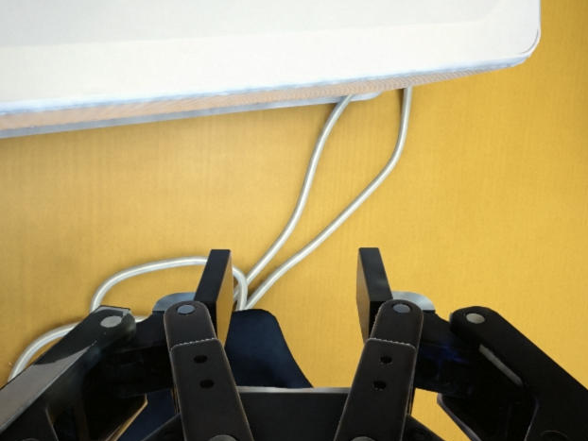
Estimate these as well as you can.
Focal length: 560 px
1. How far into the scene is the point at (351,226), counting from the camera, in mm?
Looks like 445 mm.
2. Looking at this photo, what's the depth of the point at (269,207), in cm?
About 41.6 cm.
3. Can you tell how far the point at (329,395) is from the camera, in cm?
12.7 cm from the camera.
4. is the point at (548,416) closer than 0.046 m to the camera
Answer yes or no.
No.
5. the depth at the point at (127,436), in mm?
Depth: 312 mm.
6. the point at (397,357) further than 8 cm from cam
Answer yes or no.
Yes.
